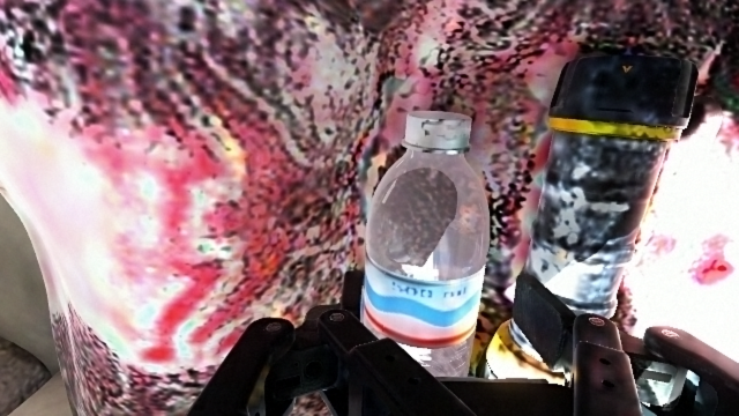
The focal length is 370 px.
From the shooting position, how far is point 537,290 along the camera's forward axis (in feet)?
0.467

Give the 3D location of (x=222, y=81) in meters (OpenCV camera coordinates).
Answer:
(-0.049, -0.042, 0.122)

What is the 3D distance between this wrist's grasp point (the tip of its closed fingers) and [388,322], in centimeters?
2.9

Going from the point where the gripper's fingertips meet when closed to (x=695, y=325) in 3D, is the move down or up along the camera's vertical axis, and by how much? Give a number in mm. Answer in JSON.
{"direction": "down", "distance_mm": 25}

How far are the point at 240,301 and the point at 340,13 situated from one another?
123mm

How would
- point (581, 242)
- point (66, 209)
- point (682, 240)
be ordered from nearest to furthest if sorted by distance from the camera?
point (66, 209)
point (581, 242)
point (682, 240)

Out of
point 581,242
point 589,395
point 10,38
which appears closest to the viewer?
point 589,395

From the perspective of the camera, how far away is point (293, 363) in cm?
10.6

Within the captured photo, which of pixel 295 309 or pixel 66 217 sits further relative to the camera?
pixel 295 309

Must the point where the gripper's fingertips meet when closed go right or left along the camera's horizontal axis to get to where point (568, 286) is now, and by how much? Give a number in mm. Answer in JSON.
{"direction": "right", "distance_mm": 60}

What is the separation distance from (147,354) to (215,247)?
6.1cm

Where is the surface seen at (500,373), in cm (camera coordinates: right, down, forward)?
(6.7, 8.5, 18.9)

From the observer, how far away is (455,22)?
0.568 feet

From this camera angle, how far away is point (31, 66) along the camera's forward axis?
4.19 inches

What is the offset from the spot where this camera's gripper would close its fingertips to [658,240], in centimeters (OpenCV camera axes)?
(11.6, -1.9, 1.7)

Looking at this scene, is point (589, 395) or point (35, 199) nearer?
point (589, 395)

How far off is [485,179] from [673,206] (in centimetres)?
9.2

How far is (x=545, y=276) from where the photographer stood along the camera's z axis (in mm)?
173

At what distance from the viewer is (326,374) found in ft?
0.364

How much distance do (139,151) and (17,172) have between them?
2.07 inches

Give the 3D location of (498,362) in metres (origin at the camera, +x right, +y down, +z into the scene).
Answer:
(0.067, 0.080, 0.193)

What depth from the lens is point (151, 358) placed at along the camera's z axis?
0.523ft

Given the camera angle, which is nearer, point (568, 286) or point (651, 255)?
point (568, 286)

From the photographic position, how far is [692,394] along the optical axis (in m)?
0.109

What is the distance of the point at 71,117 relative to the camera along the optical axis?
0.112 metres

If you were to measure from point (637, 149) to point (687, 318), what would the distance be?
109 mm

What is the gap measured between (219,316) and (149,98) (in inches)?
3.55
